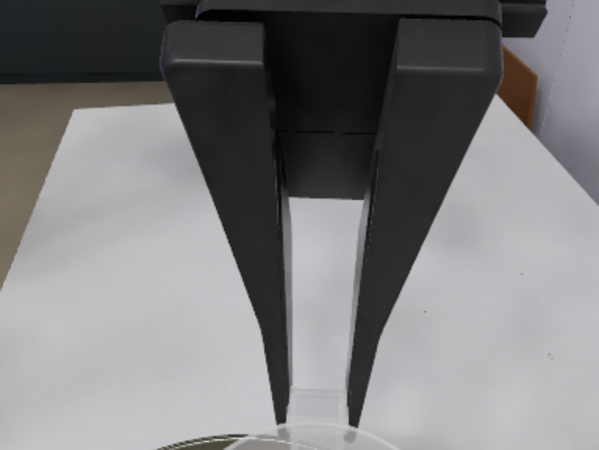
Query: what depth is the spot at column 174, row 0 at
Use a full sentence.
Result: The spot at column 174, row 0 lies at roughly 12.9 cm from the camera.
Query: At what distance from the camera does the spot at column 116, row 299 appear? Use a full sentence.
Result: The camera is separated from the spot at column 116, row 299 by 52.2 cm.
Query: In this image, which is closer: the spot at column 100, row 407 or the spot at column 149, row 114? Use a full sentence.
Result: Between the spot at column 100, row 407 and the spot at column 149, row 114, the one more in the foreground is the spot at column 100, row 407.
